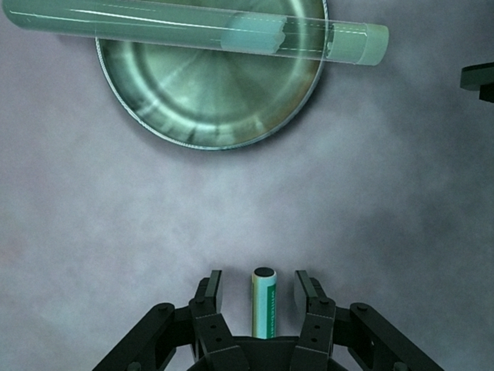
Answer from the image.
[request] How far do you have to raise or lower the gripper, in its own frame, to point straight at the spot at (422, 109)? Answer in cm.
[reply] Up by 11.7 cm
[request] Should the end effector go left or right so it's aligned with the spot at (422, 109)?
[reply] Right
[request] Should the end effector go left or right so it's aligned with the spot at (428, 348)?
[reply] Right
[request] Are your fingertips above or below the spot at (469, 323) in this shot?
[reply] Above
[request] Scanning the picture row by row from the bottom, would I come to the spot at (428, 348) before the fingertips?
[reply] Yes
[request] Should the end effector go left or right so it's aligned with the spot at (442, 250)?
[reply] Right
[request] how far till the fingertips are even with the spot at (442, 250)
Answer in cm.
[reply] 1.3 cm
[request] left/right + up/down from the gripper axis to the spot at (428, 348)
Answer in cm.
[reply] Right by 12.7 cm; down by 5.6 cm
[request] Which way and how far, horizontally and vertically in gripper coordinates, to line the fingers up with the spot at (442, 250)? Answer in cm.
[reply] Right by 13.0 cm; up by 2.0 cm
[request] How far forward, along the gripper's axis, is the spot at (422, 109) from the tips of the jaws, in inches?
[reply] 0.5 in
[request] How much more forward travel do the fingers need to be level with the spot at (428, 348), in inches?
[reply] 0.5 in
